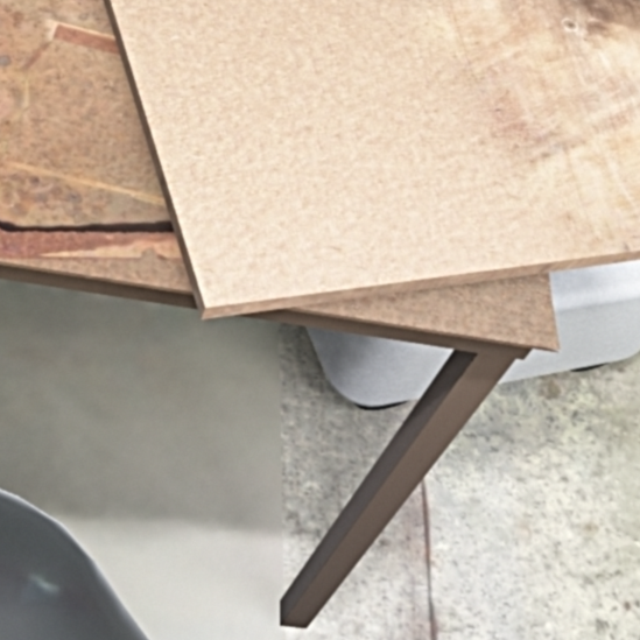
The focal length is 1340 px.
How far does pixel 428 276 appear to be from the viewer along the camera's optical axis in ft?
3.539

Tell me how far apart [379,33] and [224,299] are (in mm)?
338

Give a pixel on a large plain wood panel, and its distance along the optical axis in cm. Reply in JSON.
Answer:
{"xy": [512, 155], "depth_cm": 118.0}

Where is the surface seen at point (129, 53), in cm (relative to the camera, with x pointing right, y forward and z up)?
(-15.6, 112.0, 21.7)

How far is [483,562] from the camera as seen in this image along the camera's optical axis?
70.16 inches

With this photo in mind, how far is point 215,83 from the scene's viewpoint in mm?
1129

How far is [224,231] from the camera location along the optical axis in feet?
3.430

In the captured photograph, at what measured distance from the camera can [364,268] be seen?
3.493 feet

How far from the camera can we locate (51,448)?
5.576 ft

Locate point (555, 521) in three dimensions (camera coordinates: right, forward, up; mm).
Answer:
(327, 1859, -281)

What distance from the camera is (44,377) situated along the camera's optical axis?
69.40 inches

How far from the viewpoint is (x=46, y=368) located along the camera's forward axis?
1.771m
